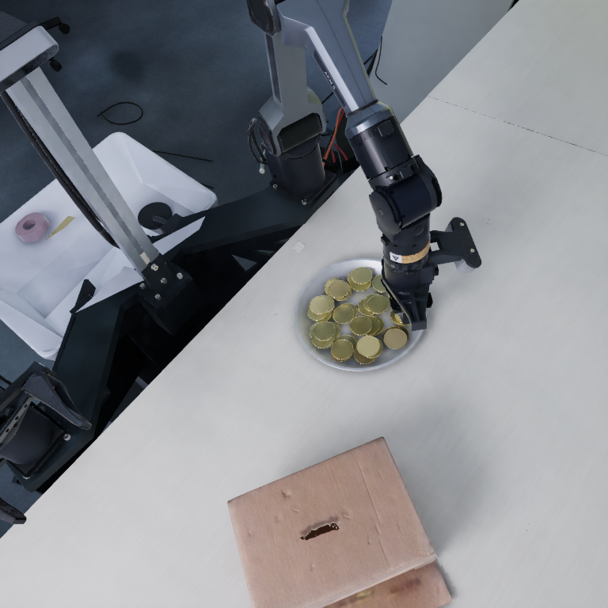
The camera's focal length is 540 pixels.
Between point (x=493, y=17) and the dull brownish-gold coin at (x=392, y=336), the one that comes first in depth is the dull brownish-gold coin at (x=392, y=336).
The light grey plate at (x=318, y=280) appears at a camera distance of 86.5 centimeters.
The distance from the camera to point (x=267, y=94) is 240.5 centimeters.
